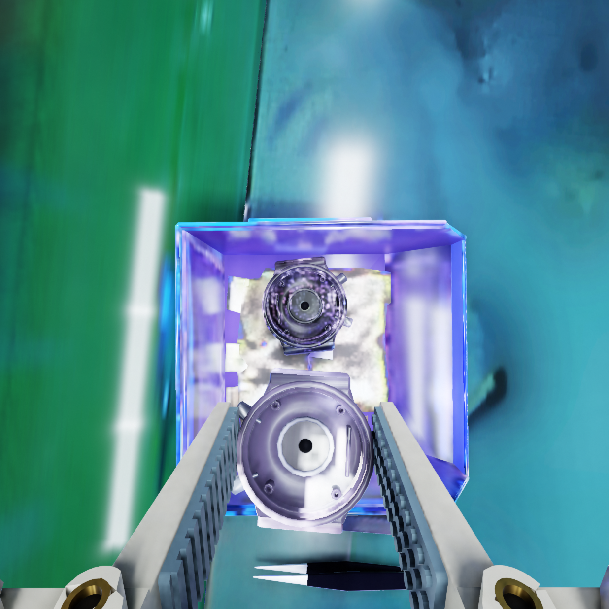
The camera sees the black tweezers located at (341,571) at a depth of 18 centimetres.
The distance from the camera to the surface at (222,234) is 13 centimetres.
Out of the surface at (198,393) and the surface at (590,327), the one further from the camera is the surface at (590,327).
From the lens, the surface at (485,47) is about 19 centimetres away.
